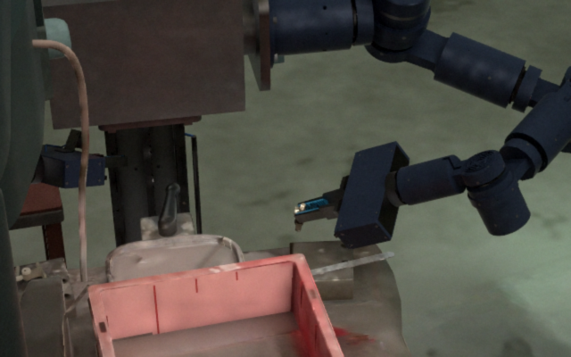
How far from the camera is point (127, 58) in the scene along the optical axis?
190.6 centimetres

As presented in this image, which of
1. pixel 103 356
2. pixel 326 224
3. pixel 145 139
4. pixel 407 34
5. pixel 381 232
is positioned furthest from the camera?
pixel 326 224

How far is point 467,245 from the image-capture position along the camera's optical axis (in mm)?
3524

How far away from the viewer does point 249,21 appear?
1956mm

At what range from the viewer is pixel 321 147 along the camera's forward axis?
155.52 inches

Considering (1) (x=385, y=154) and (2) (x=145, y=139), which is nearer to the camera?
(1) (x=385, y=154)

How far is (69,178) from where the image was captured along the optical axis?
6.419ft

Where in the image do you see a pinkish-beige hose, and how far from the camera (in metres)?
(75, 62), 1.559 metres

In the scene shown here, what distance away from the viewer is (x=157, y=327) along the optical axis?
1835mm

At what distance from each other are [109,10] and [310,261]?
480 mm

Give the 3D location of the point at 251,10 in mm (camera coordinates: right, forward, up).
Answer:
(-52, 1960, 253)

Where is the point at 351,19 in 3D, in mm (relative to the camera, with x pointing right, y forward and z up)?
(101, 1972, 241)

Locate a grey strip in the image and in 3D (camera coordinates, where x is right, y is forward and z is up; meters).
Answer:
(358,262), at (0.110, 1.968, -0.127)

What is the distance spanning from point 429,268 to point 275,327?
1642 millimetres

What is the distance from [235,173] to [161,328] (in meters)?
2.01

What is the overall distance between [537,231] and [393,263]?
430 millimetres

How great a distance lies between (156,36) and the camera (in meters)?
1.89

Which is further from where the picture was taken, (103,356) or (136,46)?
(136,46)

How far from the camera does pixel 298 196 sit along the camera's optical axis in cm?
372.9
